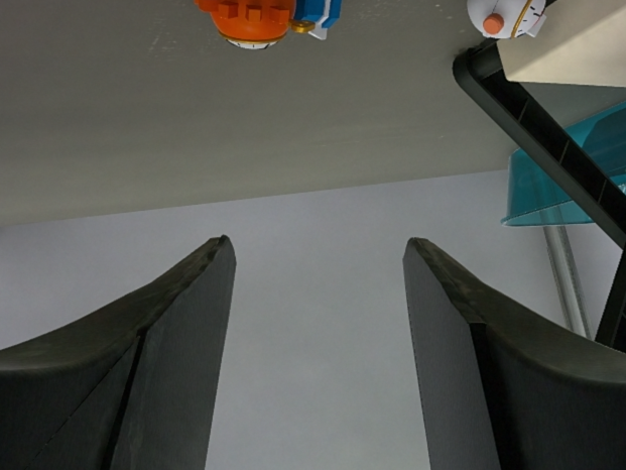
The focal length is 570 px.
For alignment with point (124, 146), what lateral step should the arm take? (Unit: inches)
Left: 4.9 inches
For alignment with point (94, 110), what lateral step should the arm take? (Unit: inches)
Left: 4.7 inches
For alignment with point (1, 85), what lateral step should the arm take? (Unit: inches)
Left: 5.5 inches
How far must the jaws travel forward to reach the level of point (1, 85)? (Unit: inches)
4.5 inches
